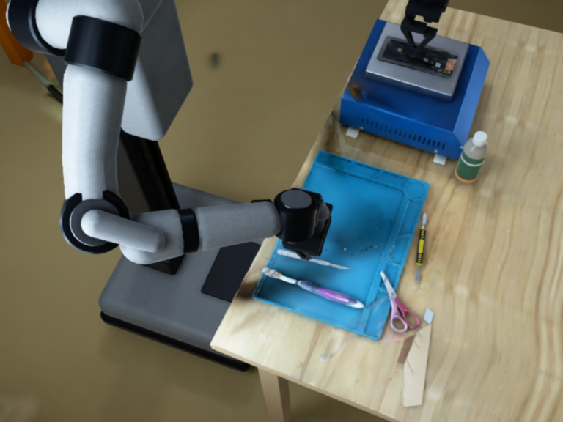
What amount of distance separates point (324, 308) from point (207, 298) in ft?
2.335

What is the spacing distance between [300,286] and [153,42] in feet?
1.653

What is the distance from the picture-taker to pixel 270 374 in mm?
1268

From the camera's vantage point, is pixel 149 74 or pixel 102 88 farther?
pixel 149 74

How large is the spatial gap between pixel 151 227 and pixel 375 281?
49.5 cm

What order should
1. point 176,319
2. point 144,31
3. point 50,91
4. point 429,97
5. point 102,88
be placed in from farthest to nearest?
point 50,91 > point 176,319 > point 429,97 > point 144,31 > point 102,88

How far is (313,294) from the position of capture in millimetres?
1153

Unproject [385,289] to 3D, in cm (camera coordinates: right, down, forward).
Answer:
(19.2, 14.6, 115.0)

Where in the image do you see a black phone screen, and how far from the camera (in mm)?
(398,52), 1304 mm

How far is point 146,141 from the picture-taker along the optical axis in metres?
1.423

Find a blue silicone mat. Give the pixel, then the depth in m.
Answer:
(380, 218), 1.231 m

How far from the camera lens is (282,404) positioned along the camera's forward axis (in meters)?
1.470

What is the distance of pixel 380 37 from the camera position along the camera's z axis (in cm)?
133.2

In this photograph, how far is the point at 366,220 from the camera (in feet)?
4.036

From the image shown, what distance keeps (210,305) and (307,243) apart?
78.4 centimetres

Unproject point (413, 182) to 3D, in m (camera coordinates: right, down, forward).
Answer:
(0.271, -0.059, 1.270)

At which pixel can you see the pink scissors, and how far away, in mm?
(394,299), 1138 mm

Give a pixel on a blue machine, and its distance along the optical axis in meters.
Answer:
(445, 131), 1.230 meters

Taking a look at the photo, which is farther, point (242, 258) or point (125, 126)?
point (242, 258)

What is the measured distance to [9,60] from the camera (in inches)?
100.33

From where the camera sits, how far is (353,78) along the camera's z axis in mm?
1305
